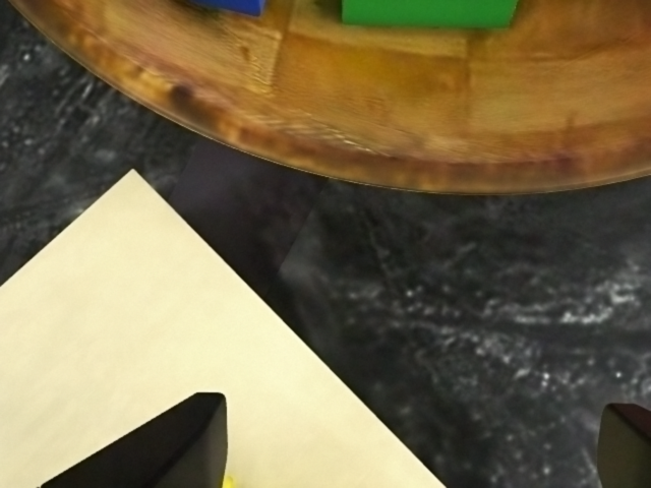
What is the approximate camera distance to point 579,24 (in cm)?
28.8

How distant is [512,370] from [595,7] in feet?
0.469

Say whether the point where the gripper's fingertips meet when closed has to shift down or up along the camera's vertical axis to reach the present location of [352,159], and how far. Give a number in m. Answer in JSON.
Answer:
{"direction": "up", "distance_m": 0.049}

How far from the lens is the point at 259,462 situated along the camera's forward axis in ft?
0.676

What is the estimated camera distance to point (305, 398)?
210mm

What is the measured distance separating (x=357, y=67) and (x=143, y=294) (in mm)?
122

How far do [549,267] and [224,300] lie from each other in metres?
0.129

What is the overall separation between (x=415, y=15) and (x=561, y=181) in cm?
11.9

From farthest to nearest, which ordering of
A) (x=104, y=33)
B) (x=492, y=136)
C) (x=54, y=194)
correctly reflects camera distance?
(x=54, y=194) → (x=492, y=136) → (x=104, y=33)

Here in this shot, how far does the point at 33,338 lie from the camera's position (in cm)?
21.2

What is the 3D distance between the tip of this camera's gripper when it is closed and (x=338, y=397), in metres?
0.104

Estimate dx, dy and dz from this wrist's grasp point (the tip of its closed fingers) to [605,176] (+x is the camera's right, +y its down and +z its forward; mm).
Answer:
(59, -44, 84)

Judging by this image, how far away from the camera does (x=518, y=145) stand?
213 mm

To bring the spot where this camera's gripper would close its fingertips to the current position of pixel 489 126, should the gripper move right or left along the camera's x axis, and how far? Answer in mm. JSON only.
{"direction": "right", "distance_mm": 40}

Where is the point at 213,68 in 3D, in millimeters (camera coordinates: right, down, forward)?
(-35, -55, 236)

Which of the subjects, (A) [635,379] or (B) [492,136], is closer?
(B) [492,136]

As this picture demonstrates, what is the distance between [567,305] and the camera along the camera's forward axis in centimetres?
27.6

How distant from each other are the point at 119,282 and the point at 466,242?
5.09 inches

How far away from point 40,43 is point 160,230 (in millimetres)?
124

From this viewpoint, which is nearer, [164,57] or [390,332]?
[164,57]

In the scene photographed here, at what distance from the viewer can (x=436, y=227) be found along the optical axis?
281mm

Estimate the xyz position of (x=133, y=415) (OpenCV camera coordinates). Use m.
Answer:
(-0.053, 0.047, 0.208)

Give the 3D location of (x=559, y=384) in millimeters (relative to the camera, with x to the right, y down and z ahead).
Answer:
(84, 51, 270)

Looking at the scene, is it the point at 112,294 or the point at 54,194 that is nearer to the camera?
the point at 112,294

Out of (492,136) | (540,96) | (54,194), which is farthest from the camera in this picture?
(54,194)

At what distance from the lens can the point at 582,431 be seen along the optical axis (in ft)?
0.875

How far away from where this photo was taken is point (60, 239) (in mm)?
218
